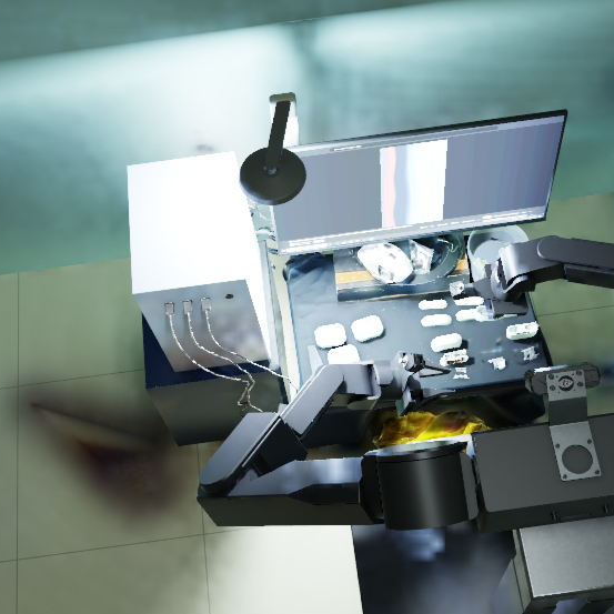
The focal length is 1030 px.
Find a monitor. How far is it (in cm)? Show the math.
Location: (425, 209)
Edge pixels: (273, 226), (551, 188)
Size in the image = sqrt((551 - 273)**2 + (226 - 188)**2) = 281 px
Physical size ~ 52.3 cm
Distance from the camera = focal length * physical size / size in the image = 1030 * 52.3 / 281 = 191.7 cm
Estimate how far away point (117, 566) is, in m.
2.174
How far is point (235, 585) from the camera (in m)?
2.143
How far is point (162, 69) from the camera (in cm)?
190.6
